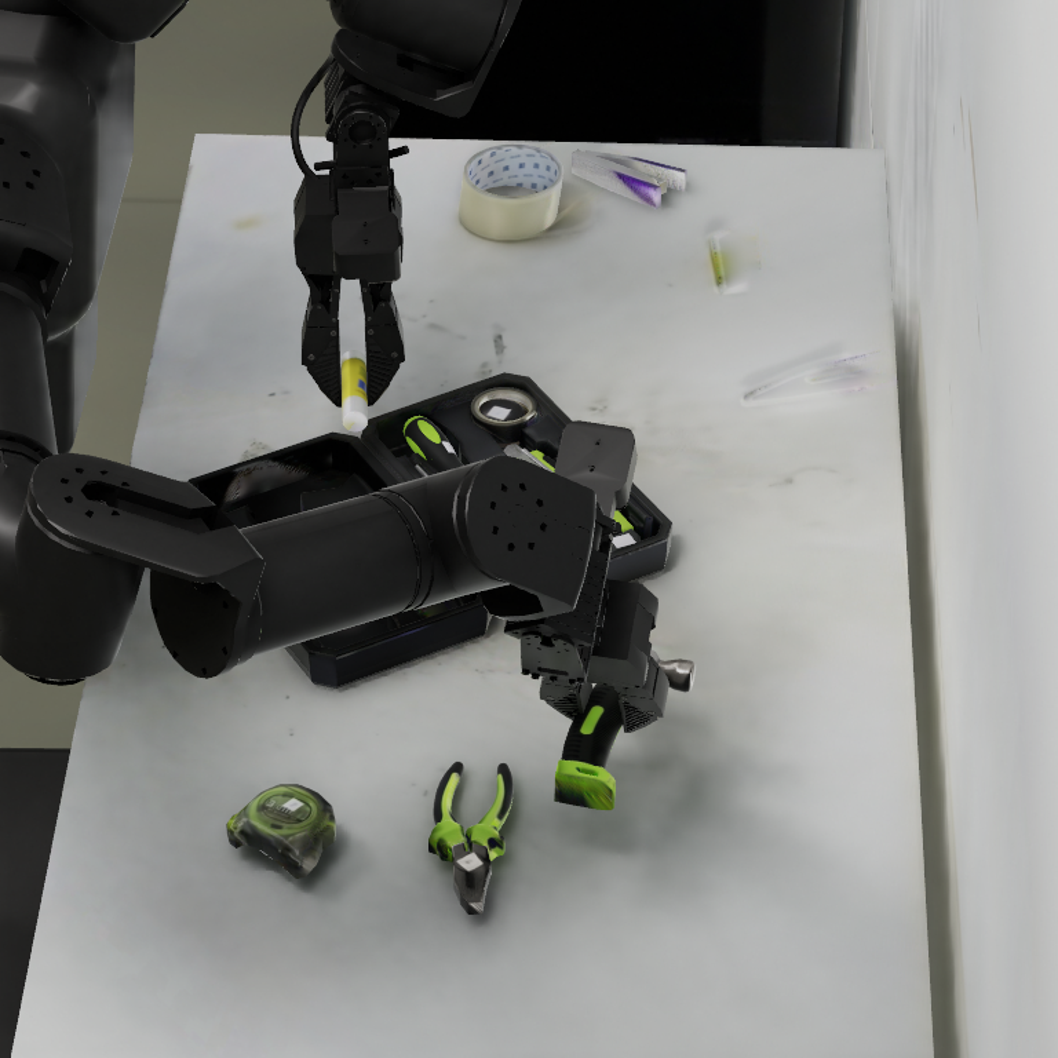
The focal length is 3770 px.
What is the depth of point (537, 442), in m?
2.94
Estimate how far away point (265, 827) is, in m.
2.59
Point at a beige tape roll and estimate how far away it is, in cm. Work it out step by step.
Position in the image: (491, 168)
Edge pixels: (461, 184), (559, 198)
Apparent span = sqrt((559 - 461)**2 + (198 - 184)**2) = 99 px
Physical span ~ 8.4 cm
Distance = focal length * physical span / apparent span = 3770 * 8.4 / 99 = 319.9 cm
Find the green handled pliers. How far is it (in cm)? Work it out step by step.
Position in the image: (473, 898)
Edge pixels: (432, 830), (503, 841)
Apparent span = sqrt((503 - 432)**2 + (841 - 830)**2) = 72 px
Physical span ~ 5.0 cm
Distance = focal length * physical span / apparent span = 3770 * 5.0 / 72 = 261.8 cm
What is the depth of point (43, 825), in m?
3.26
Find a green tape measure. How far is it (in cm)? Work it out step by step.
Position in the image: (276, 823)
Edge pixels: (246, 804), (327, 846)
Apparent span = sqrt((327 - 246)**2 + (846 - 804)**2) = 91 px
Physical span ~ 6.4 cm
Distance = focal length * physical span / apparent span = 3770 * 6.4 / 91 = 265.1 cm
